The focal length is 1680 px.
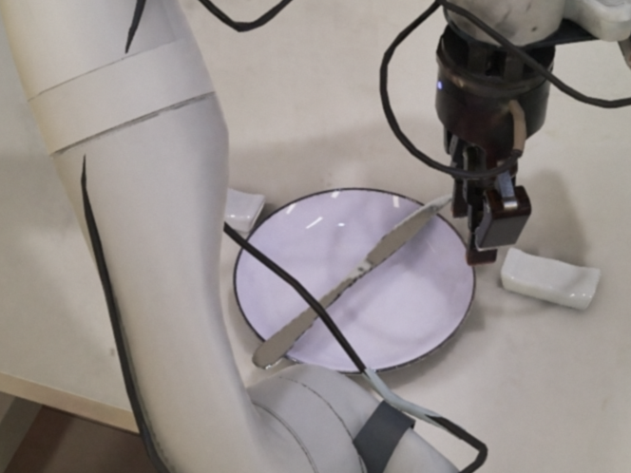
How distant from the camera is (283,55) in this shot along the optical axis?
58.10 inches

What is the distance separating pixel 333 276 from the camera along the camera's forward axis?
1.290m

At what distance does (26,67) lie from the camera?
839 mm

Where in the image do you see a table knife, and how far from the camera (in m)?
(389, 249), 1.276 m

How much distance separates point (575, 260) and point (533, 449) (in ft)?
0.600

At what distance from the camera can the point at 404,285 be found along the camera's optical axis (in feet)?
4.210

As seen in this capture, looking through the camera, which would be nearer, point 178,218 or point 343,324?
point 178,218

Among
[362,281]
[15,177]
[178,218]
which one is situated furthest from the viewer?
[15,177]

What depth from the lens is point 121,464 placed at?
1846 millimetres

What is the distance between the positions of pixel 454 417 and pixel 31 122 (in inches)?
18.14

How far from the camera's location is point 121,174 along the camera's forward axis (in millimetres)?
826

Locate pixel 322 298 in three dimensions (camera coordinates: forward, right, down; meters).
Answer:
(1.241, 0.005, 0.046)

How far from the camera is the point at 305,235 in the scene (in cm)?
131.5

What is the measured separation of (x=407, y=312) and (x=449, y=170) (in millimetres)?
250

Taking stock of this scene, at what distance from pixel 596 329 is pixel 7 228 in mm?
472

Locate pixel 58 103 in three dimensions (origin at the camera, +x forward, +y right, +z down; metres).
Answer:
(0.831, -0.127, -0.066)

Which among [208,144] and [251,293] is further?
[251,293]

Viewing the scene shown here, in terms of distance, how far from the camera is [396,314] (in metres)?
1.264
